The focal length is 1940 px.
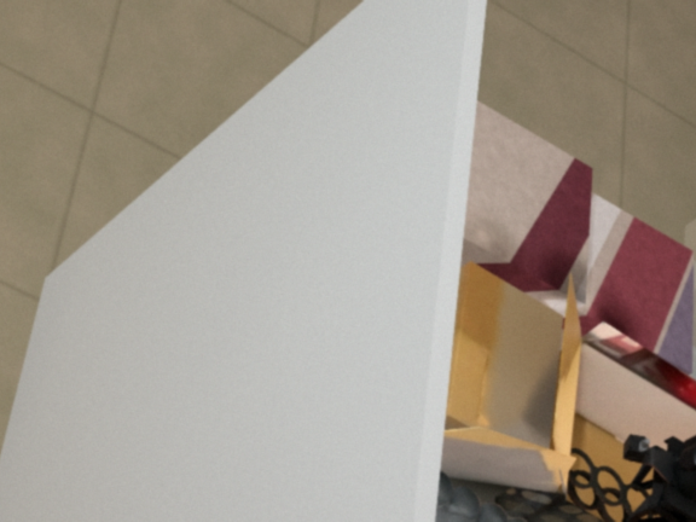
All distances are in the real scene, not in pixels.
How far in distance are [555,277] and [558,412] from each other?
0.901 feet

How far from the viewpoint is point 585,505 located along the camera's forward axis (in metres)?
2.530

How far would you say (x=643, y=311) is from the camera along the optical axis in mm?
2665

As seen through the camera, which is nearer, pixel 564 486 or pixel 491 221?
pixel 564 486

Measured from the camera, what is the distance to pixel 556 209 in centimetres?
258.2

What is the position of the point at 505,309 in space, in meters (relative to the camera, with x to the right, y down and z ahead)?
(0.198, 0.061, 2.439)

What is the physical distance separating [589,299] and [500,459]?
0.392m

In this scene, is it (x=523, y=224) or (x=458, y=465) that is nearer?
(x=458, y=465)

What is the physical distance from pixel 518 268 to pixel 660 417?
30.7cm

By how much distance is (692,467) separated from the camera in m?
2.426

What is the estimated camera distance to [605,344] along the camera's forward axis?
8.236 feet

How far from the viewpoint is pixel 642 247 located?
2.725 meters

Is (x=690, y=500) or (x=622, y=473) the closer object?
(x=690, y=500)

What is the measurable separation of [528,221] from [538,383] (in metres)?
0.237

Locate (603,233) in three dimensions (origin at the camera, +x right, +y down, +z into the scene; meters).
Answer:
(0.354, -0.038, 2.685)

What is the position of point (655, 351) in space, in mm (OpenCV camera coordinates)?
(419, 123, 2643)

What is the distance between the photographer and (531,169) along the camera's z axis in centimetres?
258.6

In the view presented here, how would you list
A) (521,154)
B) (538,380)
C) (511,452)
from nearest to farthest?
(511,452) < (538,380) < (521,154)

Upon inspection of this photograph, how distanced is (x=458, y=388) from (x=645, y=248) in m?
0.521

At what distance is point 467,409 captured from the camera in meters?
2.321

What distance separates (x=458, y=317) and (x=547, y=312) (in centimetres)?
15.1

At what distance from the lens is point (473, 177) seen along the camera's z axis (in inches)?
98.76

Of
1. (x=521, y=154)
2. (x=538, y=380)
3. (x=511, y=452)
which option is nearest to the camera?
(x=511, y=452)
